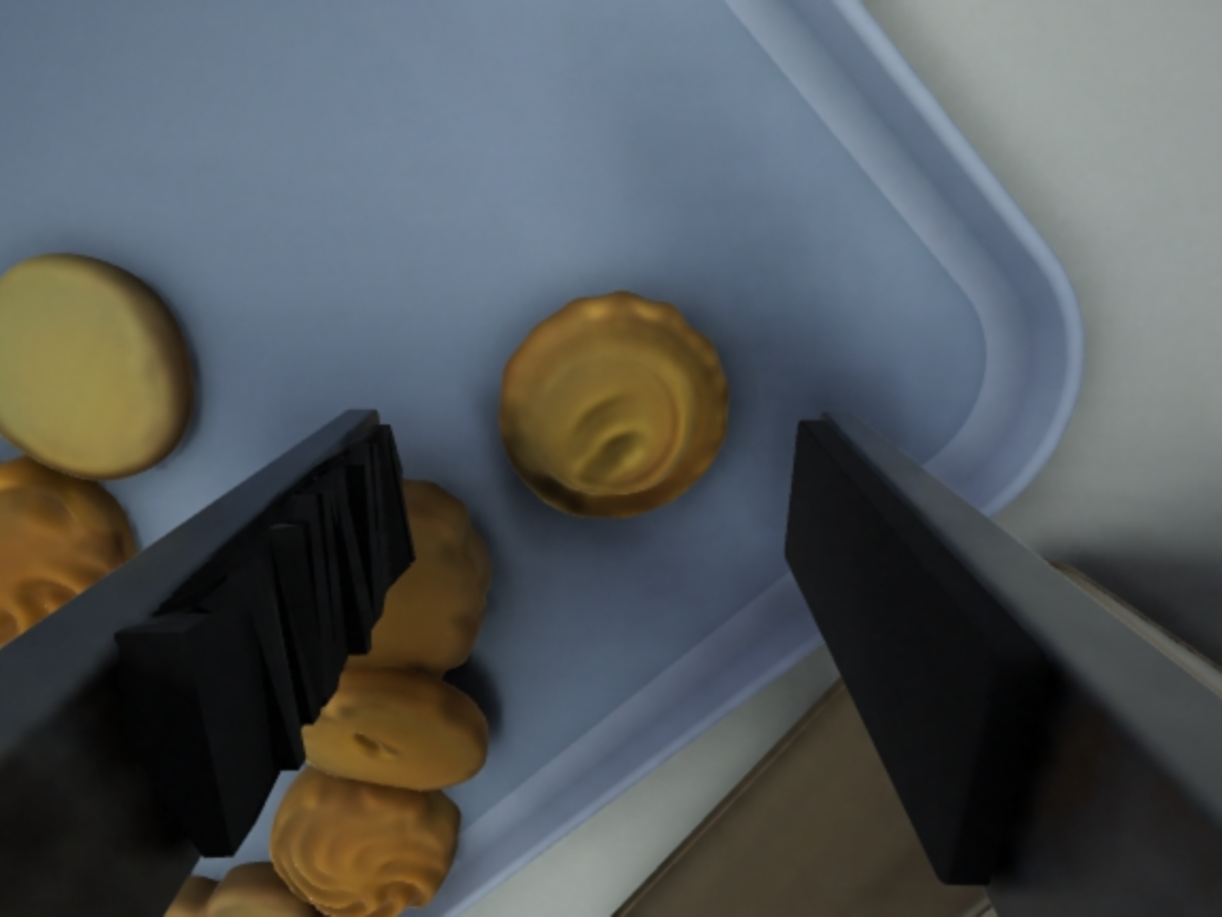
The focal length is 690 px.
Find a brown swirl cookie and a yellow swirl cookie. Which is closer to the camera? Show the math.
Brown swirl cookie: at (348, 864), depth ≈ 14.9 cm
Yellow swirl cookie: at (643, 400), depth ≈ 11.3 cm
Compare the depths: 11.3 < 14.9
Answer: yellow swirl cookie
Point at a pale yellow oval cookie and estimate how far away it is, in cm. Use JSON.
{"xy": [100, 347], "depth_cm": 11.9}
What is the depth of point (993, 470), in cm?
12.3
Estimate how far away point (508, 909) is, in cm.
18.2
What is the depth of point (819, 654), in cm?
15.1
